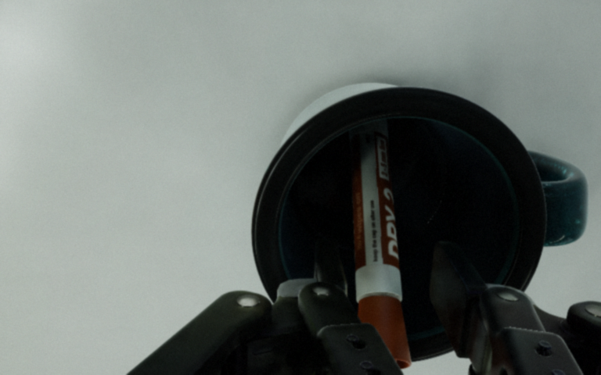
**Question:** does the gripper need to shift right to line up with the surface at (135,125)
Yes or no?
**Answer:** No.

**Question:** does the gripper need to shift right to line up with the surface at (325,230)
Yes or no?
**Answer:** No.

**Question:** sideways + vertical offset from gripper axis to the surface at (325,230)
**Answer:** 16 millimetres to the left, 18 millimetres down.

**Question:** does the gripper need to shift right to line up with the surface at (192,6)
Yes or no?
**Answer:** No.

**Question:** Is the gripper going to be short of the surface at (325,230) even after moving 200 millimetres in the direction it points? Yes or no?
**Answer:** No.

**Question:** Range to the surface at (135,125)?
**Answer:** 255 millimetres.

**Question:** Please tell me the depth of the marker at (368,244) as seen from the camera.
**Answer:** 189 millimetres.

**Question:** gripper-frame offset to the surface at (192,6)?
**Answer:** 81 millimetres to the left, 93 millimetres up, 95 millimetres forward.

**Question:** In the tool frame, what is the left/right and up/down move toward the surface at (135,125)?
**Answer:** 114 millimetres to the left, 35 millimetres up.

